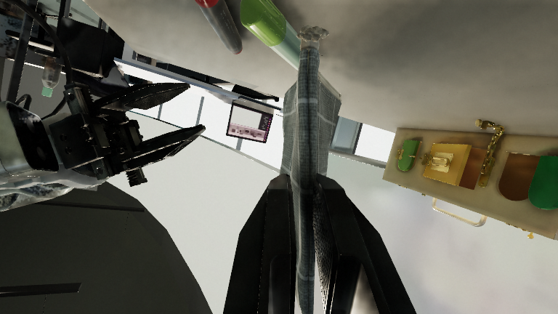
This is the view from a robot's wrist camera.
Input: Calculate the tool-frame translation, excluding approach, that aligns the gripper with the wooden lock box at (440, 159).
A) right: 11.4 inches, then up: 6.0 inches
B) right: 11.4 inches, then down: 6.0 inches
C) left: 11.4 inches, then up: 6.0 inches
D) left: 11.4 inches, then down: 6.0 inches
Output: B
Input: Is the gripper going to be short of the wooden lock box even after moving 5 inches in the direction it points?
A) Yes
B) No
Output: A
